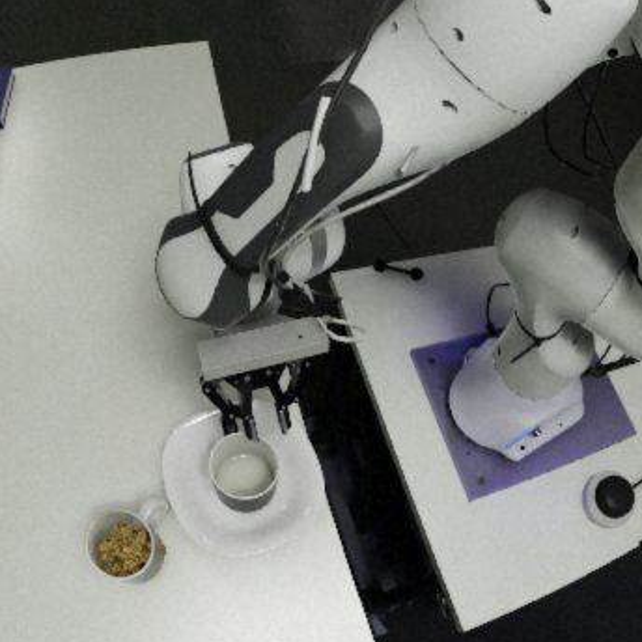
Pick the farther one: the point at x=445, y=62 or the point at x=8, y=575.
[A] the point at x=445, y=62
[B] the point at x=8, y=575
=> [B] the point at x=8, y=575
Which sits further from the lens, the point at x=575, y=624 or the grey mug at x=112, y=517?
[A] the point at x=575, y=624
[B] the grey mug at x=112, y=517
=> [A] the point at x=575, y=624
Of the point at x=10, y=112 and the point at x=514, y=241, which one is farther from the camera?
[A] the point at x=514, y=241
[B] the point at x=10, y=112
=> [B] the point at x=10, y=112
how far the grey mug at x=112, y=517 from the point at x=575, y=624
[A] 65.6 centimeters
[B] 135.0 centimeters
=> [B] 135.0 centimeters
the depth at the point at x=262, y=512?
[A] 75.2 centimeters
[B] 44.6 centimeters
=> [A] 75.2 centimeters
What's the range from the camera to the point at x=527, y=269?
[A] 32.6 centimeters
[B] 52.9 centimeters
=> [B] 52.9 centimeters
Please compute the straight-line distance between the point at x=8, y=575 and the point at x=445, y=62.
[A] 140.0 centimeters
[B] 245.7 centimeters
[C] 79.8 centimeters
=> [C] 79.8 centimeters
